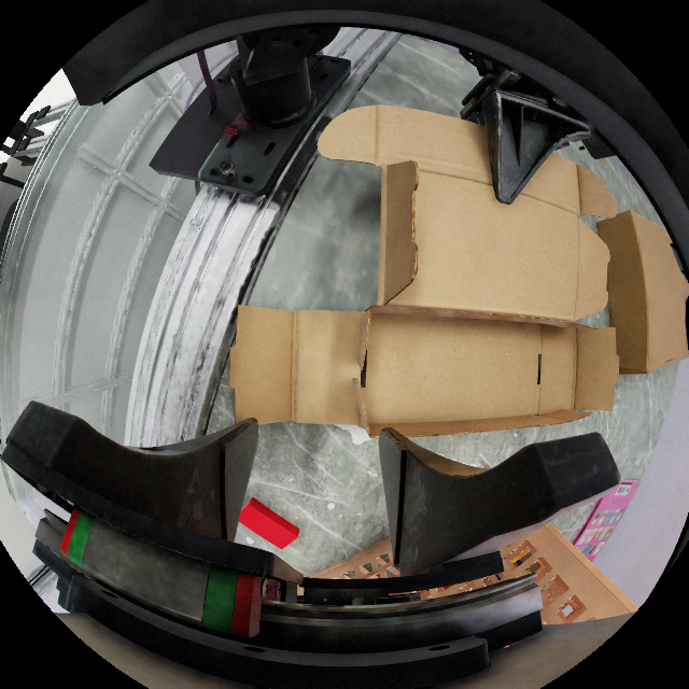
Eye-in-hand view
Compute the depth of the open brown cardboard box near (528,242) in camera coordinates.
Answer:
~15.6 centimeters
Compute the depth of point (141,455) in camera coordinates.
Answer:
~4.8 centimeters
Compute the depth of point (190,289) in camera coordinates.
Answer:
~21.5 centimeters
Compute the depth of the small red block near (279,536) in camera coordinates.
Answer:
~21.4 centimeters
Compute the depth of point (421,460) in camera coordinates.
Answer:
~8.6 centimeters
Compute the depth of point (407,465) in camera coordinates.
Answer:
~9.7 centimeters
